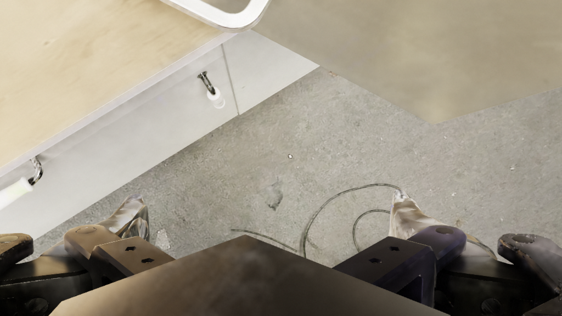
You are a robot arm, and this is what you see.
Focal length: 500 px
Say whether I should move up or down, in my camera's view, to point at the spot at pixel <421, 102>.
Up.

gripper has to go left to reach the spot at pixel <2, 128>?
Yes.

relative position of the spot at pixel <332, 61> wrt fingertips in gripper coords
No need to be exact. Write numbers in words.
Four centimetres right; six centimetres up; thirteen centimetres forward.

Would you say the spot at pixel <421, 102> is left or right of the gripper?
Right.

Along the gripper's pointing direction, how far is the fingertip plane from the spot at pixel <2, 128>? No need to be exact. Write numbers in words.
Twenty-six centimetres.

